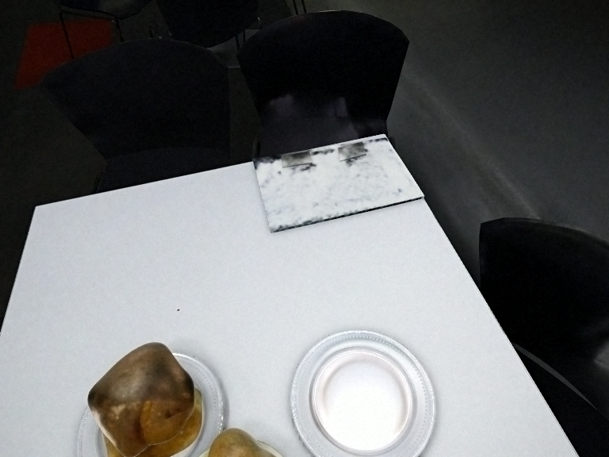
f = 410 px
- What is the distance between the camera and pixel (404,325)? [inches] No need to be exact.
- roughly 24in
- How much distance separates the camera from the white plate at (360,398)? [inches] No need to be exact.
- roughly 22in
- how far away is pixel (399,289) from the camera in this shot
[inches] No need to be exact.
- roughly 26in
